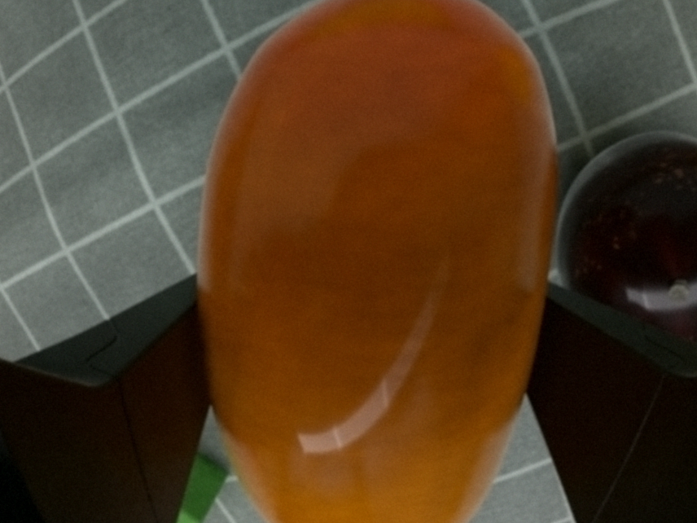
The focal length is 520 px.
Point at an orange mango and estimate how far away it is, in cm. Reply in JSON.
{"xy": [424, 239], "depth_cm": 6.0}
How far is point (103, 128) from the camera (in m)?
0.177
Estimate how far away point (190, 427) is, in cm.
7.8
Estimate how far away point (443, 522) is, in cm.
7.7
